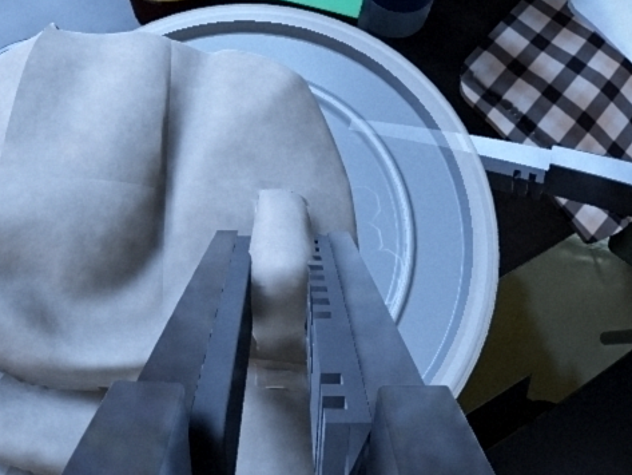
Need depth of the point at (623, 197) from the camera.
roughly 14 cm
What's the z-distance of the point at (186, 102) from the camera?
roughly 11 cm
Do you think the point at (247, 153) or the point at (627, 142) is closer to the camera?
the point at (247, 153)
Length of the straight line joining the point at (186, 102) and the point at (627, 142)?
roughly 21 cm
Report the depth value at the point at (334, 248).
roughly 9 cm
